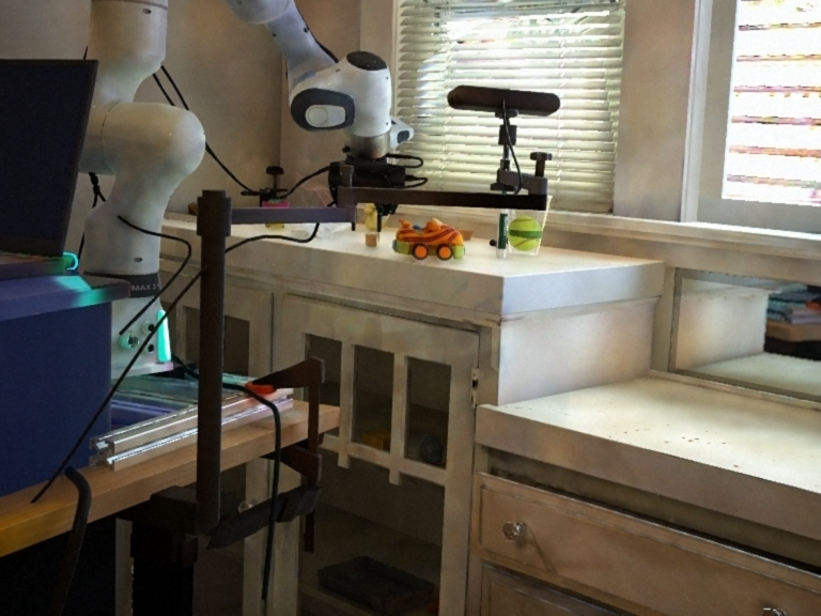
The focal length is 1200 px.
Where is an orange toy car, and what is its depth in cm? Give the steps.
Location: (430, 243)
Opposite edges: (395, 237), (462, 240)
Span in pixels = sqrt((462 - 395)^2 + (240 - 237)^2) = 67 px
Physical span ≈ 11.7 cm
Depth = focal length * physical span / span in pixels = 1200 * 11.7 / 67 = 209.6 cm
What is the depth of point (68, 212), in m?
1.47
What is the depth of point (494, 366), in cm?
195.9
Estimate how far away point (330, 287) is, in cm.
221.2
